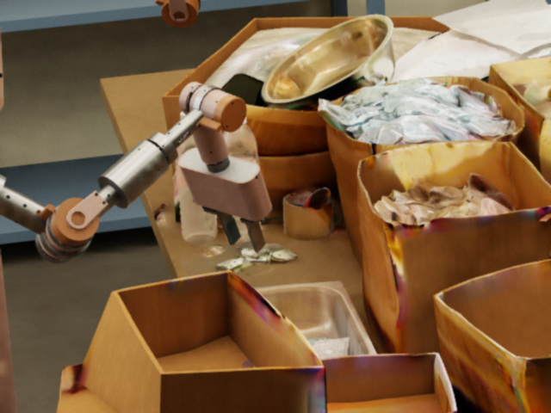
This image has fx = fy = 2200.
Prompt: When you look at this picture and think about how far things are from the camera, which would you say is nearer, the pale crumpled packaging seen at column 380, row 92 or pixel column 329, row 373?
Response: pixel column 329, row 373

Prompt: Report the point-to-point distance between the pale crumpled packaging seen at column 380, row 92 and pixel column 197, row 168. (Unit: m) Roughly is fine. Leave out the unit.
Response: 0.3

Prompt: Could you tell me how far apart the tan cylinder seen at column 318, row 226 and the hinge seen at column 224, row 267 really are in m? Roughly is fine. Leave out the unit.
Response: 0.2

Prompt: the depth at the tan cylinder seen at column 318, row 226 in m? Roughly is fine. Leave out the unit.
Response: 3.7

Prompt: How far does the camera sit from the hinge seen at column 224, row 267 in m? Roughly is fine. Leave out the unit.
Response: 3.6

